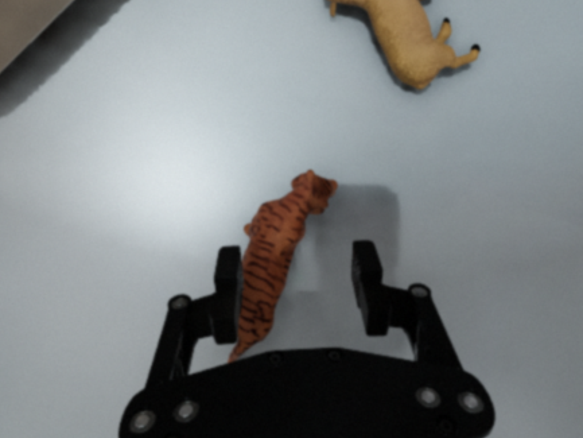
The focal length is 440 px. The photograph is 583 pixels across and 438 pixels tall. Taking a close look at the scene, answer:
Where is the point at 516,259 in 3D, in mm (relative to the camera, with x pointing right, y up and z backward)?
(139, -24, -271)

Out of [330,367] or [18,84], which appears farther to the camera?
[18,84]

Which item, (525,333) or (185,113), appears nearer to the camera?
(185,113)

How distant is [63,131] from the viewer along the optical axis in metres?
0.243

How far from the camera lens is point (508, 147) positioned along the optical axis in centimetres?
26.9

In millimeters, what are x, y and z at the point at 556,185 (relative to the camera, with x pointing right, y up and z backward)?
(167, 22, -273)

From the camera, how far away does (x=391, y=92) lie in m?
0.261

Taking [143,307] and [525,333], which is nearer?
[143,307]

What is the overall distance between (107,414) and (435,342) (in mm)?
198

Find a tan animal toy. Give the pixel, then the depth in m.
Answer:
[397, 42], 0.232 m

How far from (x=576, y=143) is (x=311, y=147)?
0.171m

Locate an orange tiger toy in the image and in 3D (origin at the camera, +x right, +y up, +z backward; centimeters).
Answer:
(257, 314), at (-1.5, -4.3, -20.4)

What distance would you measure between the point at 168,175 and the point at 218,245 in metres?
0.049

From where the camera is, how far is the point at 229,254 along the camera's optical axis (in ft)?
0.545

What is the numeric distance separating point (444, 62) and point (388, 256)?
0.379 ft

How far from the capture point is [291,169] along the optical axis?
25.6cm

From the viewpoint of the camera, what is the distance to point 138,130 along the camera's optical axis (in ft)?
0.811

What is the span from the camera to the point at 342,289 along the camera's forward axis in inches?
10.27

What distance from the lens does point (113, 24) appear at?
0.244 metres
